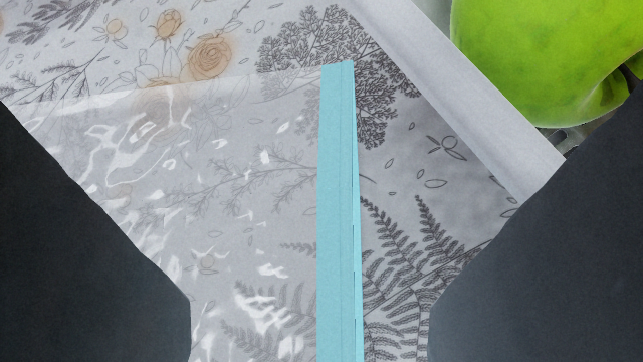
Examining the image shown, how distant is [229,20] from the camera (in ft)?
0.86

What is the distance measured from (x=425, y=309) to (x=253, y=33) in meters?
0.17

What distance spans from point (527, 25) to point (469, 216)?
0.300ft

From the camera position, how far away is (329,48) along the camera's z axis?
0.791 ft

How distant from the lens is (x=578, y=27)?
129 millimetres

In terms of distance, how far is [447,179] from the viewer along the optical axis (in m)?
0.21

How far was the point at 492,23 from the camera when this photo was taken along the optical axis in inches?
5.62

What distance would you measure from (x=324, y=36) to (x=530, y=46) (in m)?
0.13

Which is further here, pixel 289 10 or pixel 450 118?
pixel 289 10

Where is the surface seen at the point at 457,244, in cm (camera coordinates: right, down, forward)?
(6.0, 2.8, 20.0)

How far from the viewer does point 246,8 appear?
0.857 feet

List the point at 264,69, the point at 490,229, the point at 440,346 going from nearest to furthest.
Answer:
1. the point at 440,346
2. the point at 490,229
3. the point at 264,69

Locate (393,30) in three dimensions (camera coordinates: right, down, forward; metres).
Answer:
(0.018, -0.037, 0.112)

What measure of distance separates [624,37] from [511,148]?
64 mm

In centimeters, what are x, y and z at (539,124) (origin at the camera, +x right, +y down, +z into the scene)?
(8.0, -2.1, 16.5)

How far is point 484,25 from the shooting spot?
0.14m

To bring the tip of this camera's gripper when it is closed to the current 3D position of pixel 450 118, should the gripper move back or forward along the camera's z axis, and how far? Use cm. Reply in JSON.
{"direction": "forward", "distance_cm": 2.4}

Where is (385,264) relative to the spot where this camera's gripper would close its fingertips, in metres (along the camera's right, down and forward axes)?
(0.031, 0.019, 0.122)

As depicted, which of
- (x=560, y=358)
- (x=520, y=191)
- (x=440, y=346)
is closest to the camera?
(x=560, y=358)

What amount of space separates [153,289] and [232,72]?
0.662 ft

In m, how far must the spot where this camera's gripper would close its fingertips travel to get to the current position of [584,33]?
0.11

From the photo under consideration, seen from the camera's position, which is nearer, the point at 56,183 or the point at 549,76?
the point at 56,183

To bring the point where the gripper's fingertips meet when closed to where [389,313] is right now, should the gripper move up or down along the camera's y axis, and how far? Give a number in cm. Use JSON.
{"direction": "down", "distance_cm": 3.9}

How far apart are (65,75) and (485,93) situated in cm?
27.1

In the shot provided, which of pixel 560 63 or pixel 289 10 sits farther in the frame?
pixel 289 10

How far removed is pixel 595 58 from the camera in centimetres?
13.2

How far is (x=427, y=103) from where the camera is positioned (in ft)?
0.72
